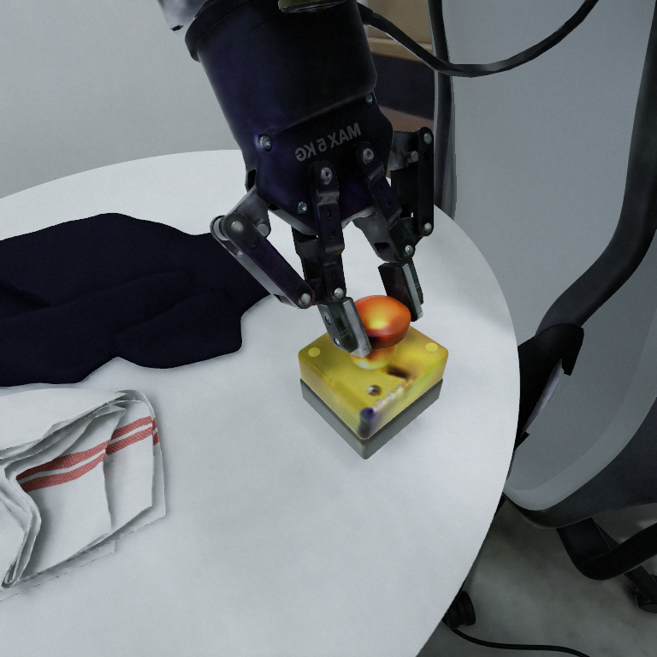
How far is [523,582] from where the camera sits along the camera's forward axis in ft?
2.909

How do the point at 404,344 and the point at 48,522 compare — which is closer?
the point at 404,344

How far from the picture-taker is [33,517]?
284 mm

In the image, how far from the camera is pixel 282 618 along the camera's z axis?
0.850 feet

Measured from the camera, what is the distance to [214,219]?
192mm

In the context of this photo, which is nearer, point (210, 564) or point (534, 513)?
point (210, 564)

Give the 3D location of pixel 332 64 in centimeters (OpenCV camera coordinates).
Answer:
(0.2, -10.5, 16.0)

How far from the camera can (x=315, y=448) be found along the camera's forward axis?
33.9cm

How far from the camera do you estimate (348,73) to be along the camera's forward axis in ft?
0.540

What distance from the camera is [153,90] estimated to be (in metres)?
1.008

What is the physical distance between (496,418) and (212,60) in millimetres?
323

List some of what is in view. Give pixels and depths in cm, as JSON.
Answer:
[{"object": "stop button", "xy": [397, 370], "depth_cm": 25.4}]

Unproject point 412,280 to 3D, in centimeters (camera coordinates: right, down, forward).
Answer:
(5.0, -2.8, 23.7)

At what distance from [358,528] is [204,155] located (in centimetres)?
74.2

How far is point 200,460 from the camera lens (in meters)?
0.339

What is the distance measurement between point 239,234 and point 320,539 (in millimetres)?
225

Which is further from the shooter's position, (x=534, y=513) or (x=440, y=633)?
(x=440, y=633)

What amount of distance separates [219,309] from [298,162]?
0.275 meters
